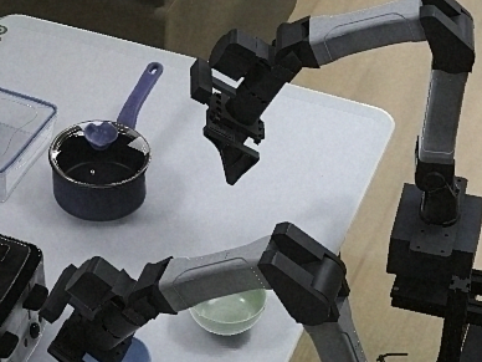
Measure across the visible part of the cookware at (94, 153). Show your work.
Real size ≈ 16.8 cm
Edge pixels: (49, 153), (151, 153)
Apparent size = 151 - 49 = 102 px
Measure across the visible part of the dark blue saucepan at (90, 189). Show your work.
Real size ≈ 15.5 cm
Edge pixels: (52, 182), (143, 200)
Apparent size = √((143 - 52)² + (200 - 182)²) = 93 px
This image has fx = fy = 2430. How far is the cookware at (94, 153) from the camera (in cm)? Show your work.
Distance = focal length × real size / apparent size = 2430 × 16.8 / 102 = 400.2 cm
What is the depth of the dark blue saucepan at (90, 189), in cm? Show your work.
Distance = focal length × real size / apparent size = 2430 × 15.5 / 93 = 405.0 cm
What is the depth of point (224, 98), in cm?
388.8
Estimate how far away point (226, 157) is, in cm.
387.8
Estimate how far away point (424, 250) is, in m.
3.98
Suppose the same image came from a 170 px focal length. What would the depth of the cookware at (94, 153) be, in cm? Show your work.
Distance = focal length × real size / apparent size = 170 × 16.8 / 102 = 28.0 cm
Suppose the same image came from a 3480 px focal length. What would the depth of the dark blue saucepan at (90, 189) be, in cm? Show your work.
Distance = focal length × real size / apparent size = 3480 × 15.5 / 93 = 580.0 cm
